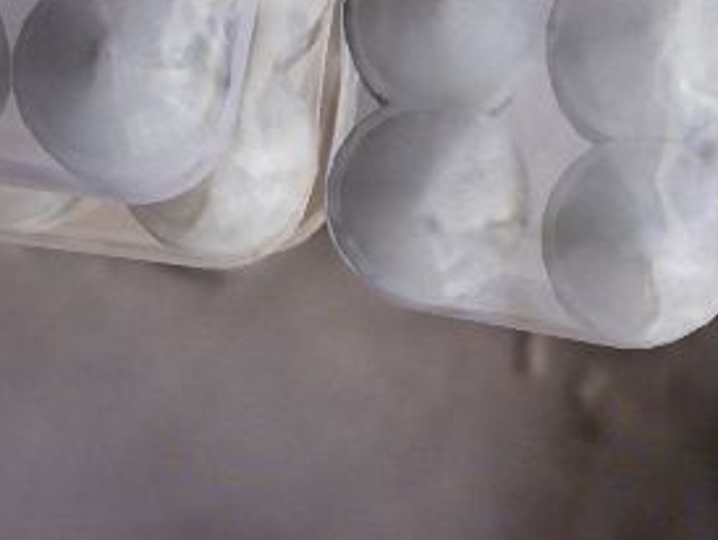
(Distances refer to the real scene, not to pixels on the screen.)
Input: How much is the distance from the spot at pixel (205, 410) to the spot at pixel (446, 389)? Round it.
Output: Approximately 2 inches.
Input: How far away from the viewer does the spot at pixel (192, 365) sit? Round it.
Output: Approximately 37 inches.
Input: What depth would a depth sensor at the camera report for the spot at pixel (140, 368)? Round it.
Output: Approximately 37 inches.
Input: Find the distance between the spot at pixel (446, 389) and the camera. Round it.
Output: Approximately 36 inches.
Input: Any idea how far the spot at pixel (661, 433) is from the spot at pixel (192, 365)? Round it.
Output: Approximately 4 inches.
